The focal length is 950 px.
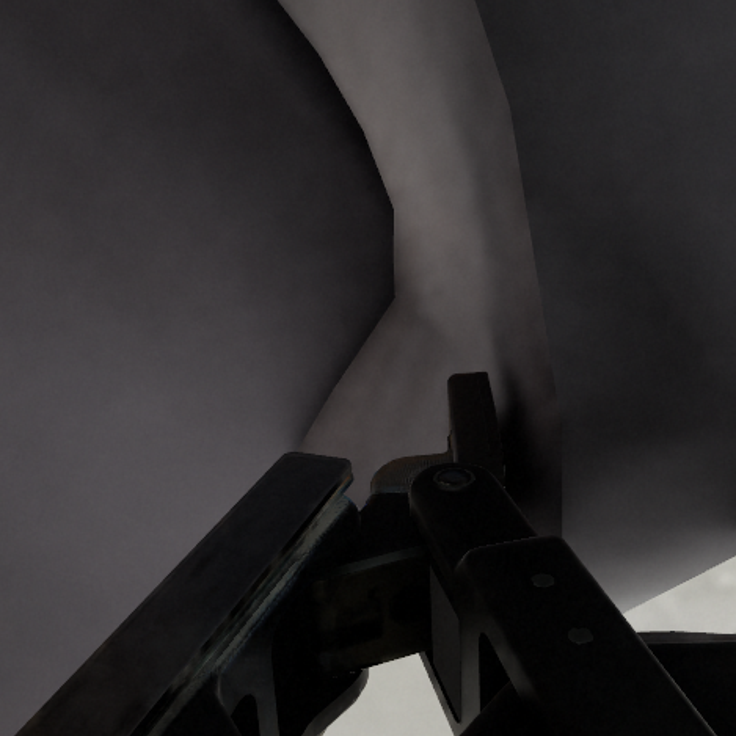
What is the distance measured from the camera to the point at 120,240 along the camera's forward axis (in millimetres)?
466

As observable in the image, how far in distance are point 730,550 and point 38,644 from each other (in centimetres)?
47.3

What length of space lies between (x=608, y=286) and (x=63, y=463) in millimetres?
444

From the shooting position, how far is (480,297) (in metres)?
0.171

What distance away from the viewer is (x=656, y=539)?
0.471ft

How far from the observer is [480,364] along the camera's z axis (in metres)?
0.196

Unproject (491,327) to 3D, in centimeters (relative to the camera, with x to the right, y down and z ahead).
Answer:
(2.1, -0.7, 16.2)

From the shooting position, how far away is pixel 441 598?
112 millimetres

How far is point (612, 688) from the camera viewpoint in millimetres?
79

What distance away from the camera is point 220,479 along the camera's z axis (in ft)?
1.654

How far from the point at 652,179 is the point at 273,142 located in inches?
14.32

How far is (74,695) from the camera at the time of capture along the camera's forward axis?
84mm

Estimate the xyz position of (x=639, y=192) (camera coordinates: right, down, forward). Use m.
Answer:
(0.030, -0.019, 0.102)

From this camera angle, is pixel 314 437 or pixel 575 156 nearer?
pixel 575 156

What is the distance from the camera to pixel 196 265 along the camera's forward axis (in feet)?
1.535

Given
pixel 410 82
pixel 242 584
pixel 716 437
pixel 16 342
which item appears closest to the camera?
pixel 242 584

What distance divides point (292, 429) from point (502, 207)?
38.4cm

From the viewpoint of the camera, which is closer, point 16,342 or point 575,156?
point 575,156

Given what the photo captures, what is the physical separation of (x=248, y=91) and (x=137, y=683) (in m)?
0.389

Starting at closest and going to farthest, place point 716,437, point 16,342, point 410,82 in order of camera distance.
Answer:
point 716,437
point 410,82
point 16,342

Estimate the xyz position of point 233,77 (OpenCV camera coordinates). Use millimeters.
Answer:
(-62, -134, 438)

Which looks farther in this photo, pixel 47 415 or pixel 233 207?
pixel 47 415

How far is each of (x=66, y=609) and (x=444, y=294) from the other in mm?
376
